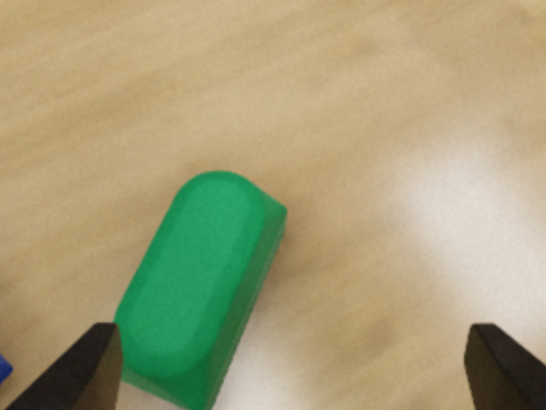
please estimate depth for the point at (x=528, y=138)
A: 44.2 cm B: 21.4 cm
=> B
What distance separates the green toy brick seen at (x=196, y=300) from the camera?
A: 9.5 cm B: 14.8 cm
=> B
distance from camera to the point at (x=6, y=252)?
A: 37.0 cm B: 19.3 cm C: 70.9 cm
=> B
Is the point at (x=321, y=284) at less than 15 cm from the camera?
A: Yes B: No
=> B
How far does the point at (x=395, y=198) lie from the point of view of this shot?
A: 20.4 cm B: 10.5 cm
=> A
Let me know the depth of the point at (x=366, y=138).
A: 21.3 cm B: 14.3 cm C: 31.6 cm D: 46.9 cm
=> A
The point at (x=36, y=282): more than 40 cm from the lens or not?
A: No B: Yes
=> A
